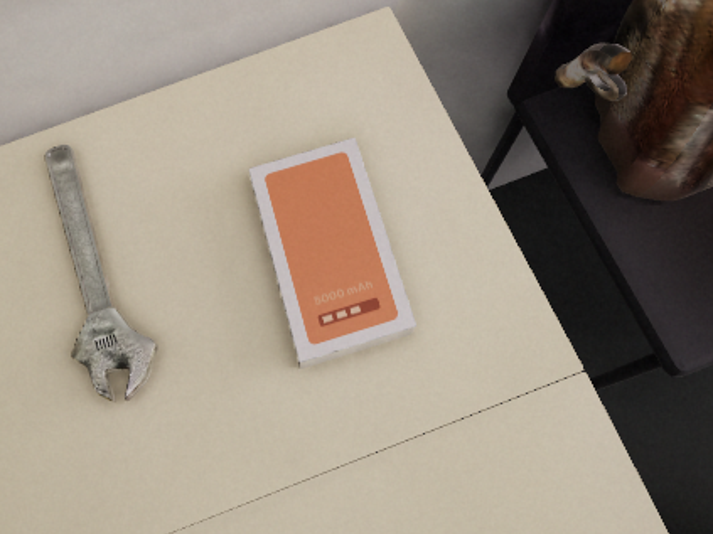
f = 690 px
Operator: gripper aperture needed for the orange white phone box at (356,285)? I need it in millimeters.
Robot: 102 millimetres
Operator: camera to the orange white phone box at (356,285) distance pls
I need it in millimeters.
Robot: 575 millimetres
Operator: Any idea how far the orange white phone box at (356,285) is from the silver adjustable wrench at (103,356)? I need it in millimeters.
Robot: 222 millimetres
